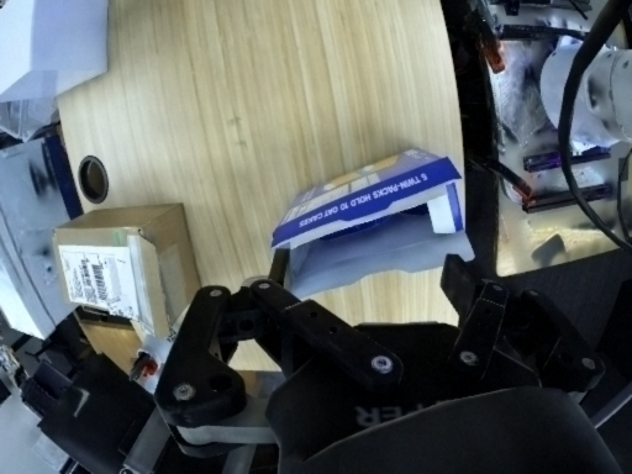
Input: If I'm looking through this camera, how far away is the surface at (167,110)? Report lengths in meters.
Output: 0.376 m
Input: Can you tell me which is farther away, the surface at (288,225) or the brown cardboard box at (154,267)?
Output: The brown cardboard box at (154,267)
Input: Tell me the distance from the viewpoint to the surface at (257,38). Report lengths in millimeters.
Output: 326 mm
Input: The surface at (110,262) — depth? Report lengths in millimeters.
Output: 351 mm
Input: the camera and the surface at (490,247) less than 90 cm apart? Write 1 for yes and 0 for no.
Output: 0
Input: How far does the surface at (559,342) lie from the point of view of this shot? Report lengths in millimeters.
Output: 74 mm
